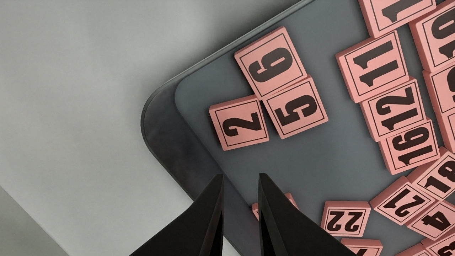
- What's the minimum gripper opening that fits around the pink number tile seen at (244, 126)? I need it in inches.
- 1.2 inches
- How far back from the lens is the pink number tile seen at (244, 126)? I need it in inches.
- 6.7 inches
